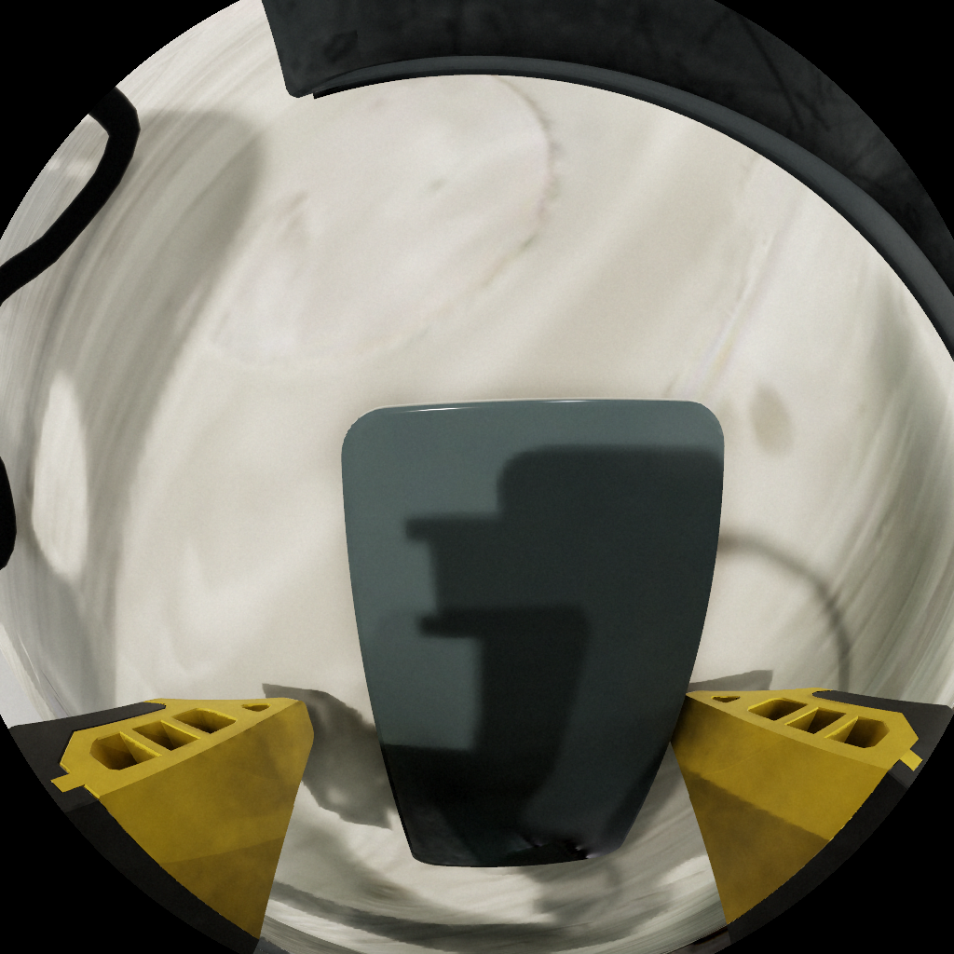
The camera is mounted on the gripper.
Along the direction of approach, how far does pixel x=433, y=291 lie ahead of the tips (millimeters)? That'd be 8 mm.
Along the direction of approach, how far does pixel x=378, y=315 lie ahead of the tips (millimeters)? That'd be 9 mm.
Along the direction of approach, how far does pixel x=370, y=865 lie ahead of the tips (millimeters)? That'd be 9 mm.
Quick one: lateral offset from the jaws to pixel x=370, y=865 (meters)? Approximately 0.052 m left.
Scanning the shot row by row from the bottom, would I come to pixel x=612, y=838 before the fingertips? Yes.
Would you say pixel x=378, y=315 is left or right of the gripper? Left for pixel x=378, y=315.
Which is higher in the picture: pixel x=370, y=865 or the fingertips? In the picture, the fingertips appear higher than pixel x=370, y=865.
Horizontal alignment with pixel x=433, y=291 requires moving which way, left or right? Left, I think.
